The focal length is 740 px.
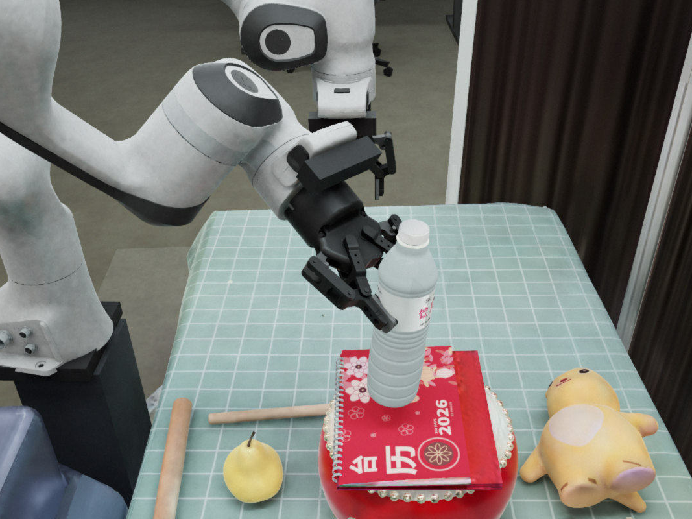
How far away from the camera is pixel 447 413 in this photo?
0.85 meters

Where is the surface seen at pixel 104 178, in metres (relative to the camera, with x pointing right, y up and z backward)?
(-0.229, 0.077, -0.703)

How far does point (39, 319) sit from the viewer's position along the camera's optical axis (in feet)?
3.59

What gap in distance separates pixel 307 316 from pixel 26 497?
497 mm

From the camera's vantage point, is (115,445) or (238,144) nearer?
(238,144)

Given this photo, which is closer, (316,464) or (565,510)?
(565,510)

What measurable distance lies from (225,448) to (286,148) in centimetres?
46.0

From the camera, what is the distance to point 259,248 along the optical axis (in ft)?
4.71

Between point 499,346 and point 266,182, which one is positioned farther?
point 499,346

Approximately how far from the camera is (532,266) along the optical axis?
4.454ft

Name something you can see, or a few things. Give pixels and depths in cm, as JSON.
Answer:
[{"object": "plastic water bottle", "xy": [404, 294], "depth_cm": 71.7}, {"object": "red spiral calendar", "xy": [432, 425], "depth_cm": 83.9}, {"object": "yellow toy animal", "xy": [574, 452], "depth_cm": 87.9}, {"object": "pear", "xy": [261, 474], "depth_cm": 90.3}, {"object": "brown wooden rod", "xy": [170, 494], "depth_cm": 92.0}, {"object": "wooden drumstick", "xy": [227, 418], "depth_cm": 104.3}]

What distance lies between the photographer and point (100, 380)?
1.16 meters

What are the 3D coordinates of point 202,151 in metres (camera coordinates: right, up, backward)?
(-0.137, 0.104, -0.708)

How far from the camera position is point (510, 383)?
1.10 metres

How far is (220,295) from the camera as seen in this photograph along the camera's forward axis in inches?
51.54

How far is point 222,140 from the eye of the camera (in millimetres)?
705

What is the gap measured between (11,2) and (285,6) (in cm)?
44.0

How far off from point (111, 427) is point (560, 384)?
720mm
